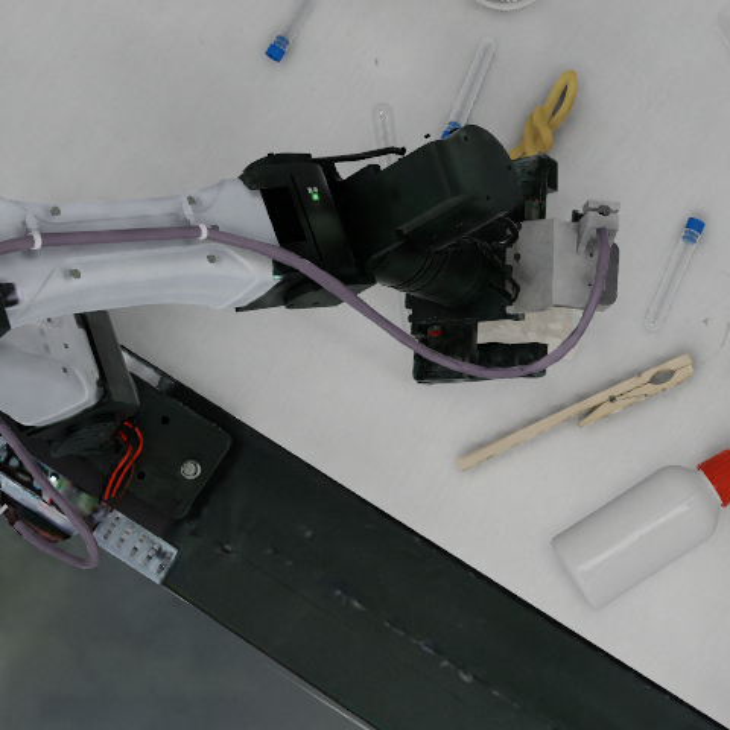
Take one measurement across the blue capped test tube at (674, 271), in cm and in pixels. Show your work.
Actual size ≈ 7.7 cm
Endpoints: (650, 329), (693, 229)
Size in the image = √((693 - 650)² + (329 - 229)²) = 109 px
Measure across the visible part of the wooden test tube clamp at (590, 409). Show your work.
Actual size ≈ 17.6 cm
Endpoints: (460, 468), (691, 364)
Size in the image = √((691 - 460)² + (468 - 364)²) = 253 px
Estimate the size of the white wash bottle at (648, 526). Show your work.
Actual size ≈ 11.5 cm
Endpoints: (570, 577), (713, 485)
Size in the image = √((713 - 570)² + (577 - 485)²) = 170 px
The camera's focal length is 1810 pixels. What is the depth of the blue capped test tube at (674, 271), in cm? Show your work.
Depth = focal length × actual size / size in the image = 1810 × 7.7 / 109 = 127.9 cm
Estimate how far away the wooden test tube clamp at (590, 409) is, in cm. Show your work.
Depth = focal length × actual size / size in the image = 1810 × 17.6 / 253 = 125.9 cm
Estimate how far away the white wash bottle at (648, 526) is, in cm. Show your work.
Depth = focal length × actual size / size in the image = 1810 × 11.5 / 170 = 122.4 cm
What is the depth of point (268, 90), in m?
1.327
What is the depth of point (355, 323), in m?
1.295
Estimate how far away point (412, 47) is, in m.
1.325
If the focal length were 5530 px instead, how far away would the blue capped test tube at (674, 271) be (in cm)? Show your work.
Depth = focal length × actual size / size in the image = 5530 × 7.7 / 109 = 390.7 cm
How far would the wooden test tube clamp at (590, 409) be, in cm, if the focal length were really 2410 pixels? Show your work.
Depth = focal length × actual size / size in the image = 2410 × 17.6 / 253 = 167.7 cm
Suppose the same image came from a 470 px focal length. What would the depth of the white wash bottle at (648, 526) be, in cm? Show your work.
Depth = focal length × actual size / size in the image = 470 × 11.5 / 170 = 31.8 cm
